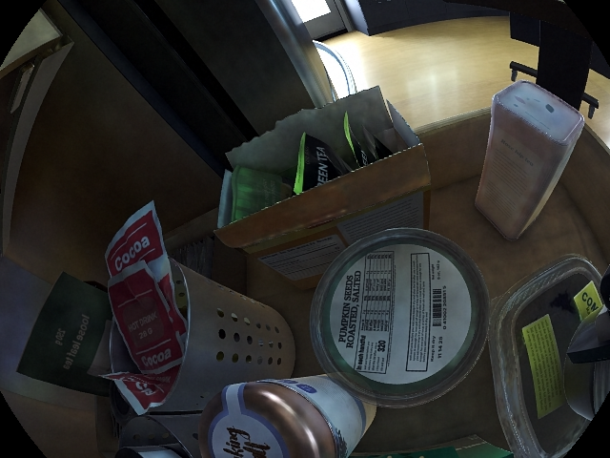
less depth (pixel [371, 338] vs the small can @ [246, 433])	small can @ [246, 433]
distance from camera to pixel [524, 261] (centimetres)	16
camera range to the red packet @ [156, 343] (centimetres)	13
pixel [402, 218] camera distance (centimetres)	15
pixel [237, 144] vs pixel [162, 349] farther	pixel [237, 144]
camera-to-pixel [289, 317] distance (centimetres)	24
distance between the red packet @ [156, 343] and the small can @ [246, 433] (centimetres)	10
